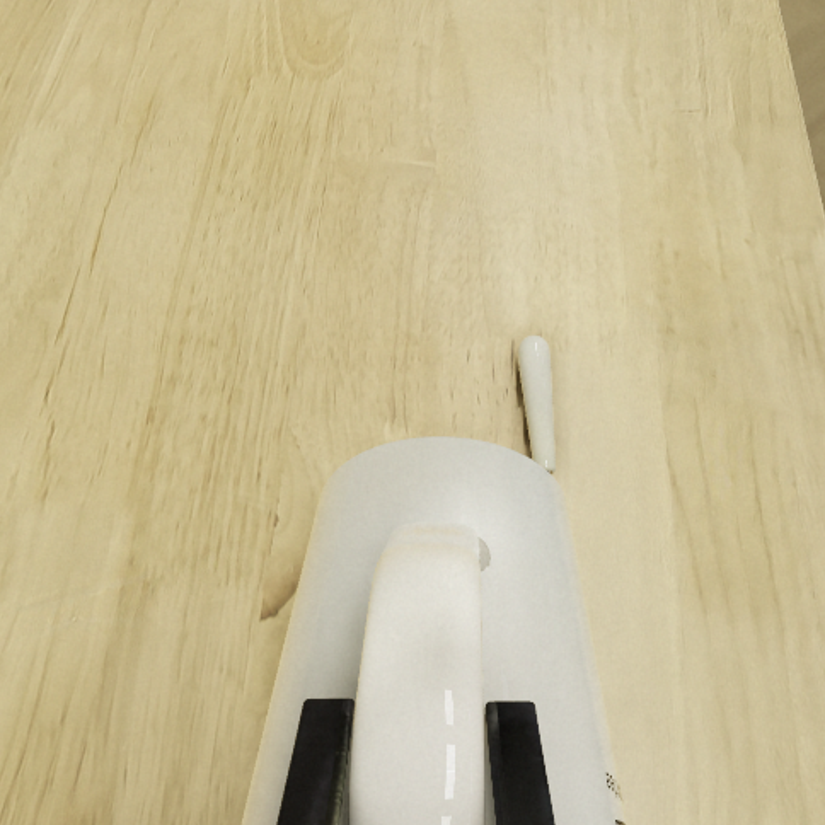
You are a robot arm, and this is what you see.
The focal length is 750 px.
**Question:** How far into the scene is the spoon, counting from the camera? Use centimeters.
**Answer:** It's about 30.3 cm away.

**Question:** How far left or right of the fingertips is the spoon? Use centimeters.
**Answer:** Maybe 4.1 cm to the right.

